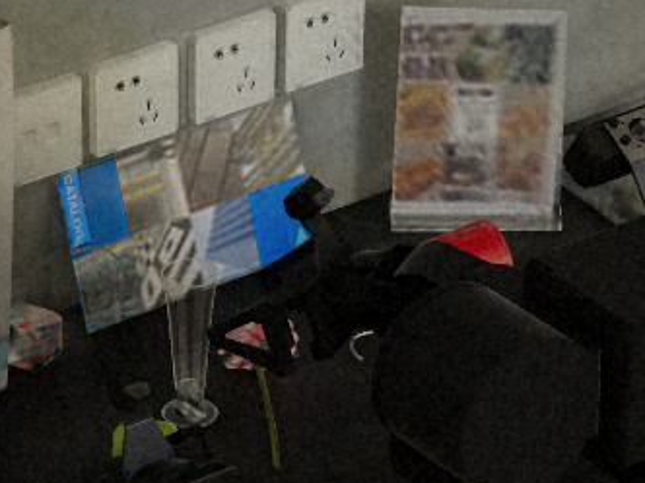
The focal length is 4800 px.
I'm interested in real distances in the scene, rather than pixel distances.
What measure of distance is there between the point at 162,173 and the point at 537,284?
0.914 meters

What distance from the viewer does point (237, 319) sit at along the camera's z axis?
12.752 ft

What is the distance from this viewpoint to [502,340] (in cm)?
321.0

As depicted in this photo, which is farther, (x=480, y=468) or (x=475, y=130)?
(x=475, y=130)

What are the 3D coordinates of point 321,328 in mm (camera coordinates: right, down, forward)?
(-1, 71, 3879)

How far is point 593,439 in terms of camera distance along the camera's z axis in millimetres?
3305

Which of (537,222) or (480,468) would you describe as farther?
(537,222)

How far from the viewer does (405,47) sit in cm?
422.3

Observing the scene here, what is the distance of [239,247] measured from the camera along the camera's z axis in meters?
4.226

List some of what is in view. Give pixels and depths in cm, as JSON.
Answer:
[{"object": "clear drinking glass", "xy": [187, 338], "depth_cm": 397.5}, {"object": "picture card", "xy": [449, 154], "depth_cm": 427.6}]

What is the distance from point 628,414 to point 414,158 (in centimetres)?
103.4

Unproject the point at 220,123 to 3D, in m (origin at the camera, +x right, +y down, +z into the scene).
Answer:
(-0.089, -0.104, 4.198)

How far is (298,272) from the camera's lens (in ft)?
12.796

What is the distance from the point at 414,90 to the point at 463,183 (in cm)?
10.3

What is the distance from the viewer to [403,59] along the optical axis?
4.229m

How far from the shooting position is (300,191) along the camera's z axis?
3.865 metres

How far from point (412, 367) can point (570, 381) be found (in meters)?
0.107
